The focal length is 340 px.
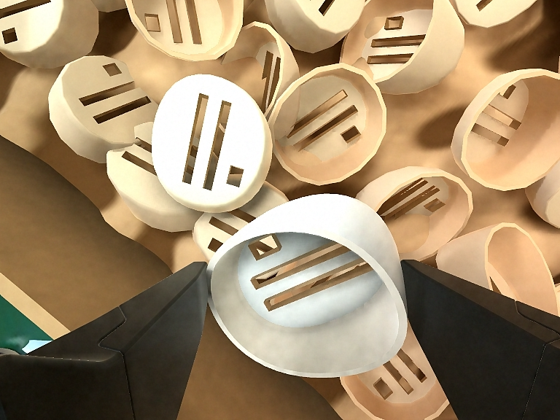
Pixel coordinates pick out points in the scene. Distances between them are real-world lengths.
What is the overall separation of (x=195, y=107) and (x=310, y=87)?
0.206 ft

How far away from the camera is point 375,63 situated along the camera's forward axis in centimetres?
19.2

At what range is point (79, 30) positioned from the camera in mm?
173

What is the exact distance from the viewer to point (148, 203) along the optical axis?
0.547 feet

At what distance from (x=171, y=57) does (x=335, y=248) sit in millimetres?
135

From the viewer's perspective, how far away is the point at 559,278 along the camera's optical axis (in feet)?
0.68

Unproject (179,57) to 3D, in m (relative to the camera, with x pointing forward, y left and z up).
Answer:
(0.158, 0.046, 0.070)

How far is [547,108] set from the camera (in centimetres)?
16.8

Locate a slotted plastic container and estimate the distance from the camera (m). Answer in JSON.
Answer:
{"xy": [369, 320], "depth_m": 0.112}

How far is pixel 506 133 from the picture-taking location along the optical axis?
0.18m

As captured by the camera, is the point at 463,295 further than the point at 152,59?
No

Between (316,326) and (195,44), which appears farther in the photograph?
(195,44)

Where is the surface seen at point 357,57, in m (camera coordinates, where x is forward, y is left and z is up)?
(0.198, -0.045, 0.087)

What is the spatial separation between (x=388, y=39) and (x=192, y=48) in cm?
10.5

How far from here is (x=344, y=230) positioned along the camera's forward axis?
8.5 centimetres

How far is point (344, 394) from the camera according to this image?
0.20 metres

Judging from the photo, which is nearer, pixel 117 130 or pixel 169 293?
pixel 169 293

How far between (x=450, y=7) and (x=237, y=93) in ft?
0.35
